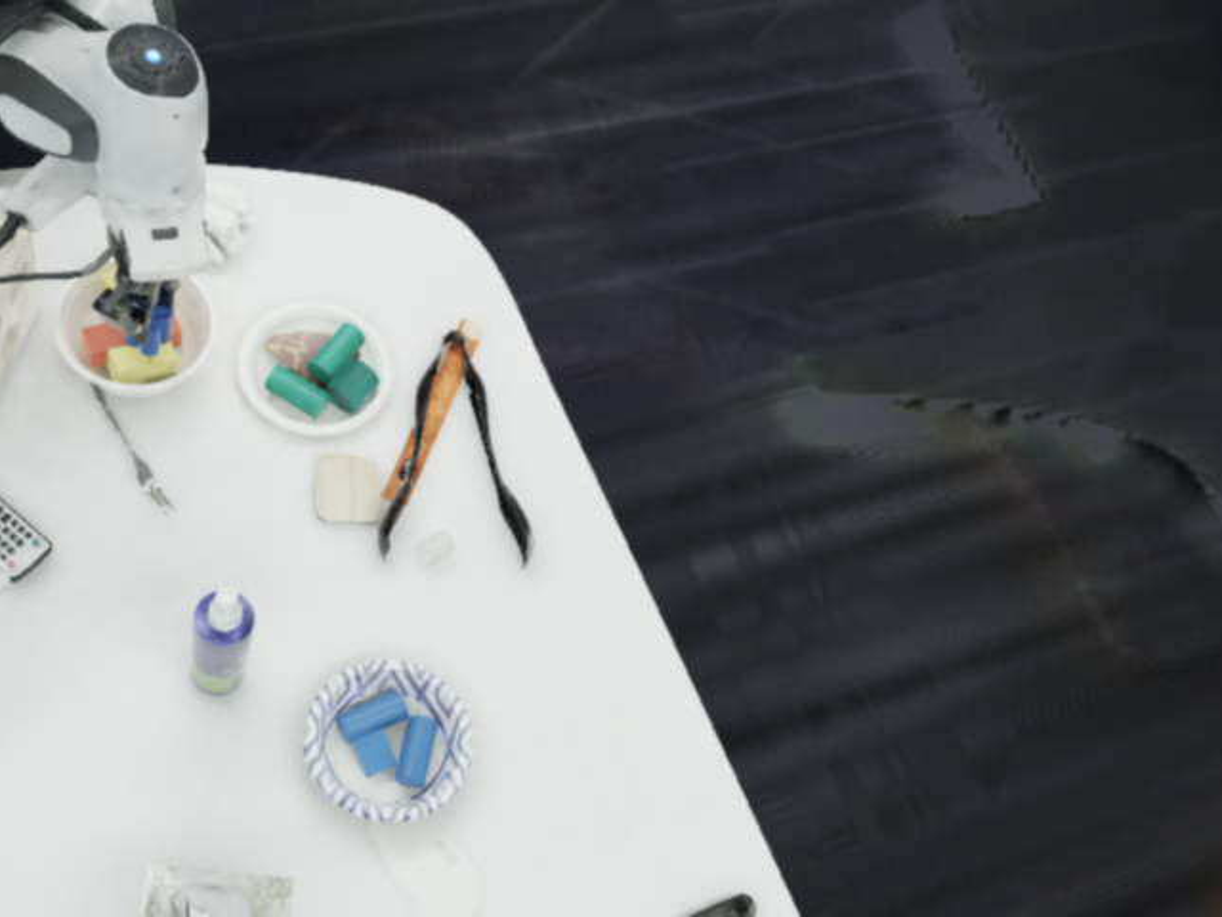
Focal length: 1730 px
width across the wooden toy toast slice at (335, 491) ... 0.06 metres.
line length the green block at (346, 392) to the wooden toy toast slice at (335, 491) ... 0.10 metres.
